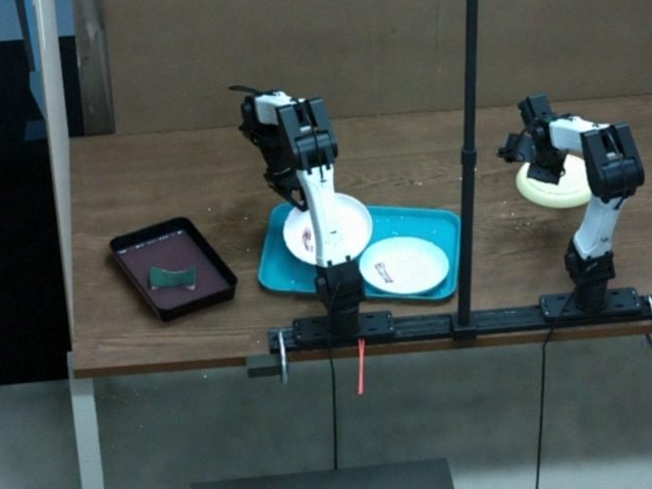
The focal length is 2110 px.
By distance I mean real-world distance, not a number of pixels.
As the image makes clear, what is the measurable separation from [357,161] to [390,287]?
0.46m

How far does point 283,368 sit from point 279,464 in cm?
90.1

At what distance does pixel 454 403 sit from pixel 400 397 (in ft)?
0.44

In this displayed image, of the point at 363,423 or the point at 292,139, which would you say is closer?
the point at 292,139

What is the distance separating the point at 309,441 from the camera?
5.04 m

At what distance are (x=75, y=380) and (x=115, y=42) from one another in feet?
2.69

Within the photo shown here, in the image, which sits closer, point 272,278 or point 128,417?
point 272,278

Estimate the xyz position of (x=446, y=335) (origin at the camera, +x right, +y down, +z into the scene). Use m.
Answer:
(0.240, 0.182, 4.205)

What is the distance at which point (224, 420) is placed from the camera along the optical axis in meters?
5.11

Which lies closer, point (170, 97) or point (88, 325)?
point (88, 325)

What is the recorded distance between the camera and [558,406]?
5.13m

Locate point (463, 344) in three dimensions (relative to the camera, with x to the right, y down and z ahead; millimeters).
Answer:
(274, 200, 4217)

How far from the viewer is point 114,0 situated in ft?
14.95

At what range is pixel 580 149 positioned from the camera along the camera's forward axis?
4049 millimetres

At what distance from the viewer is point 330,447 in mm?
5025

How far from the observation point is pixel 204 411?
5131 millimetres

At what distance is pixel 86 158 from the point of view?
4706 millimetres
